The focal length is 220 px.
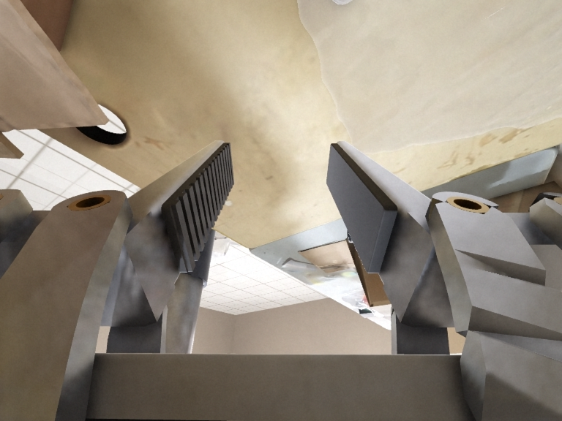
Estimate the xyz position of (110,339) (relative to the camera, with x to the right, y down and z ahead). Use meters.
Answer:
(-0.034, 0.026, 0.045)

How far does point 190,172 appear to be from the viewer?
0.067 meters

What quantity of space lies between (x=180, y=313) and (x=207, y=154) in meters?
0.559

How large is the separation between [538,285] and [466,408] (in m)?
0.015

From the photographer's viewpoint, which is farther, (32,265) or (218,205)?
(218,205)

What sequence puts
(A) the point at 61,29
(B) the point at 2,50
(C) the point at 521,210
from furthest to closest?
(C) the point at 521,210 > (A) the point at 61,29 > (B) the point at 2,50

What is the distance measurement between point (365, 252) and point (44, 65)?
127mm

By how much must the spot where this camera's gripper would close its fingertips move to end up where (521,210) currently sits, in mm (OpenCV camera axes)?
(429, 24, 290)

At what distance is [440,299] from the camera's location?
0.043 m

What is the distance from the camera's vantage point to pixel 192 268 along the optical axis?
0.060 meters

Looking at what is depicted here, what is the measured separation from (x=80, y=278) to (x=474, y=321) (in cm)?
3.9

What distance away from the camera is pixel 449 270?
0.092ft

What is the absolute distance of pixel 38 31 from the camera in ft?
0.247

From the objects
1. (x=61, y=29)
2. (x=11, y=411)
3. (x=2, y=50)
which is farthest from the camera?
(x=61, y=29)

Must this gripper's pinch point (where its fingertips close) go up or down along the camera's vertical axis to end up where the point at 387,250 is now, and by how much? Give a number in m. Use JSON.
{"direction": "down", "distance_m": 0.033}

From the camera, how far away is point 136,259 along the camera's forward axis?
0.135 ft

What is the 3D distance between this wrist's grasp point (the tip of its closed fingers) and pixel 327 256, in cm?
55.1

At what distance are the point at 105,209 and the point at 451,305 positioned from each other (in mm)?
50

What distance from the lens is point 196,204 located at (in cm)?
6.4

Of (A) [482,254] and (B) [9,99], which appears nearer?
(A) [482,254]

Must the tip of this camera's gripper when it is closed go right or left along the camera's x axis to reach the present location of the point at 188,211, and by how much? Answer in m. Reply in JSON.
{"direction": "left", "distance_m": 0.023}

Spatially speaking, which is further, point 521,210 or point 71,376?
point 521,210

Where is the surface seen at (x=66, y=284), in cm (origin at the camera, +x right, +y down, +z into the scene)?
(-2.2, 0.8, 2.3)

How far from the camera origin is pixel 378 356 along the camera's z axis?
0.85 inches

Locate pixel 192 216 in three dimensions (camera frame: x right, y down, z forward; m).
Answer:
(-0.024, 0.002, 0.061)

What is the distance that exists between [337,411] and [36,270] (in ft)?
0.109

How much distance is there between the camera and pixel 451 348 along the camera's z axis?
112.8 cm
